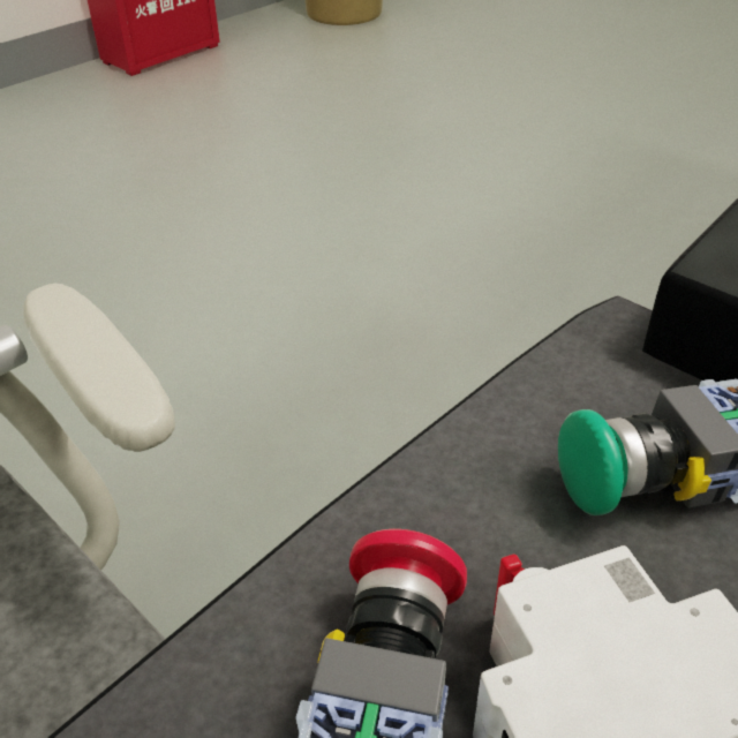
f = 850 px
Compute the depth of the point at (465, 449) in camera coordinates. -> 0.352 m.
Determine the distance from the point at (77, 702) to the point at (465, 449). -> 0.363 m.
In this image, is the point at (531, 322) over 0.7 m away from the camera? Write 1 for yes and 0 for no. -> 1
